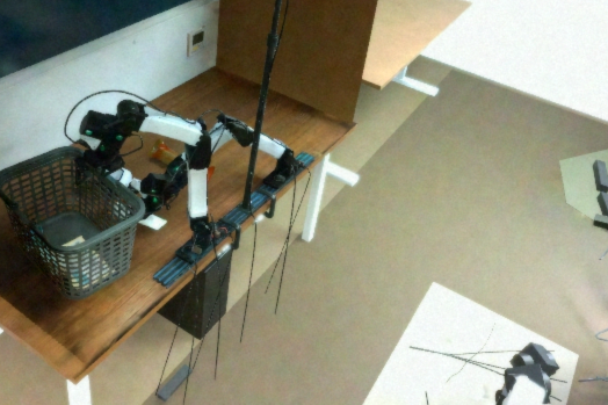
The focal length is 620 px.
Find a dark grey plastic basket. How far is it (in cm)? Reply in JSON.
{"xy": [77, 225], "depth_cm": 209.2}
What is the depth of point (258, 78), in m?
3.065
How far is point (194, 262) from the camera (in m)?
2.040
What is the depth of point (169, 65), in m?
2.858
